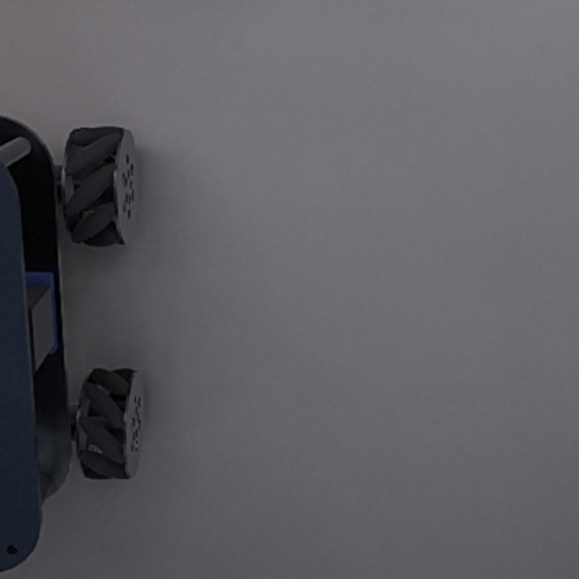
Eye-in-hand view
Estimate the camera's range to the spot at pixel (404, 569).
1.260 m

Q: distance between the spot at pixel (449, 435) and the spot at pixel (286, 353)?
0.261 m

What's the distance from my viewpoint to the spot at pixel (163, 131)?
1.036 m

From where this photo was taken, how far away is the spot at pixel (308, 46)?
1.002 m

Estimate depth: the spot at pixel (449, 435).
1.184 m

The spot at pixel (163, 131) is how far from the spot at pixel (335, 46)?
0.238 m

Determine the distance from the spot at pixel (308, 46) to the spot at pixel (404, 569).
0.772 m

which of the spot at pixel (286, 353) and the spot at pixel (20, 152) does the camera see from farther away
the spot at pixel (286, 353)

